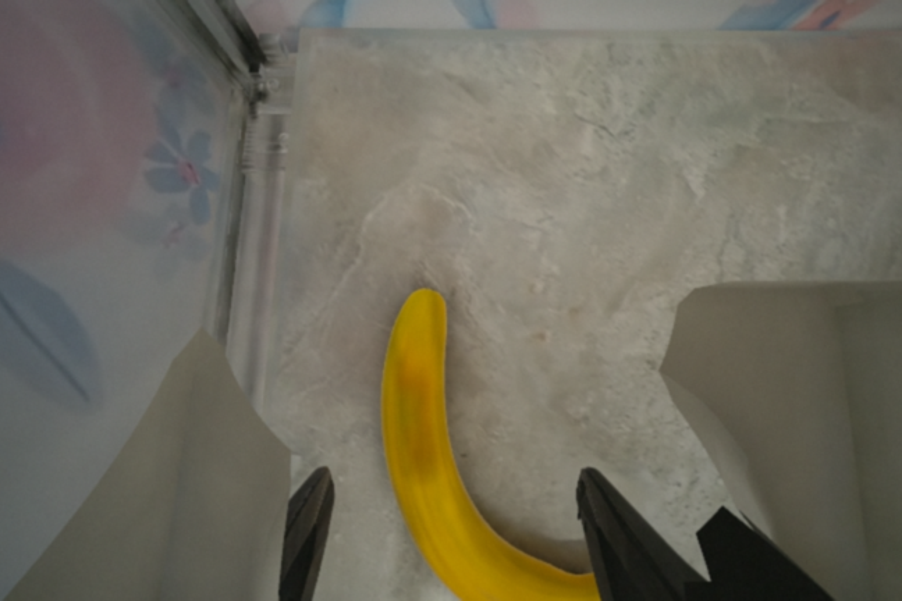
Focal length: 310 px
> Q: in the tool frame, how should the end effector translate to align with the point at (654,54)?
right: 13.4 cm; up: 15.0 cm
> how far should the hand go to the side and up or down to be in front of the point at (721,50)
right: 17.8 cm; up: 15.2 cm
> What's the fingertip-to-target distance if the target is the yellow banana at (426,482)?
~3.9 cm
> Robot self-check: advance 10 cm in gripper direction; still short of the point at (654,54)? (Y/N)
Y
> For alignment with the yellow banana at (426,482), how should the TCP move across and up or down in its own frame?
left: 1.2 cm; down: 3.1 cm
